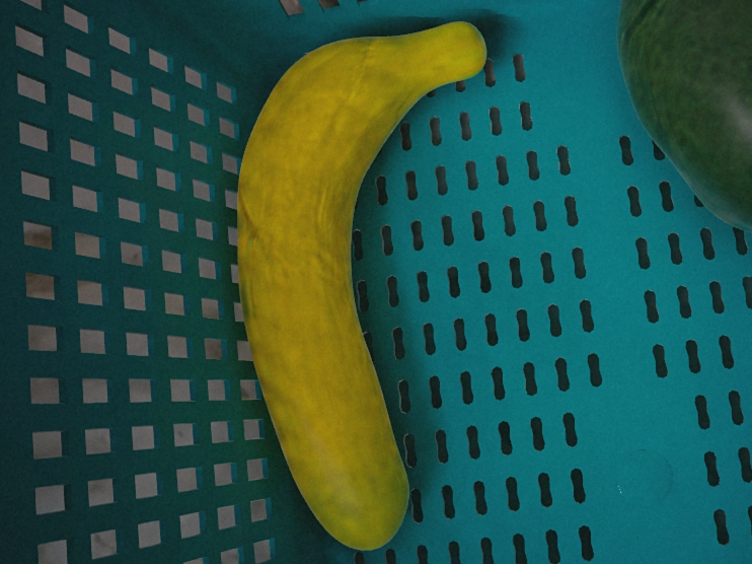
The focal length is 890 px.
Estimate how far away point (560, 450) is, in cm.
24.4
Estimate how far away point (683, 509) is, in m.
0.238
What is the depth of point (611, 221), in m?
0.252
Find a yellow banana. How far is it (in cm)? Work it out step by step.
Location: (293, 148)
Edges: (297, 486), (376, 36)
Apparent size = sqrt((376 - 297)^2 + (486 - 36)^2) = 457 px
True size ≈ 12.1 cm
Distance from the camera = focal length * true size / apparent size = 890 * 12.1 / 457 = 23.6 cm
